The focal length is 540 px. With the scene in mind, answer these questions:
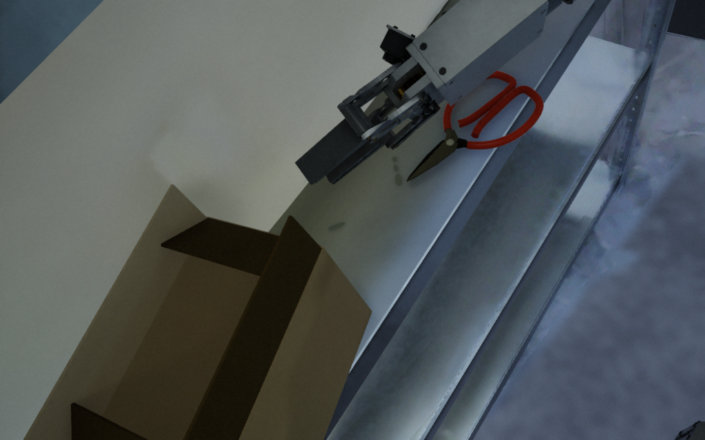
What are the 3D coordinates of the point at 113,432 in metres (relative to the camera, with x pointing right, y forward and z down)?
(-0.141, 0.318, 0.126)

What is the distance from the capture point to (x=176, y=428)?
43.3cm

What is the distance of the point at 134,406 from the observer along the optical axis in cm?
38.5

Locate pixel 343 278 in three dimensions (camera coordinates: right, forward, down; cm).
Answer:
(-0.7, 41.3, 4.5)

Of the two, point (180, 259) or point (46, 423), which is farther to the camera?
point (180, 259)

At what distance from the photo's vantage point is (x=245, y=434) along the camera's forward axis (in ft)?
1.079

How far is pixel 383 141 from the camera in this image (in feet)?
1.544

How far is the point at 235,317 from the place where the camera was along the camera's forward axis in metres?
0.475

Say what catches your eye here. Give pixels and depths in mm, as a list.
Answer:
- red handled scissors (504, 98): 548 mm

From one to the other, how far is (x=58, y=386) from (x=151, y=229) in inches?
4.30

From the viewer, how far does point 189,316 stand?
1.374ft

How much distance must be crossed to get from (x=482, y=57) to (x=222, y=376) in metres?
0.276

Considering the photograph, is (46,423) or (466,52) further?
(466,52)

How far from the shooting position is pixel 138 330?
37.2cm

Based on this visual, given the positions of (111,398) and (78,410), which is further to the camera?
(111,398)

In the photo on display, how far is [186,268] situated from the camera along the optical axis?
1.325 ft

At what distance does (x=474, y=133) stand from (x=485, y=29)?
0.569ft

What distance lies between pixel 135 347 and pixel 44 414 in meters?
0.070
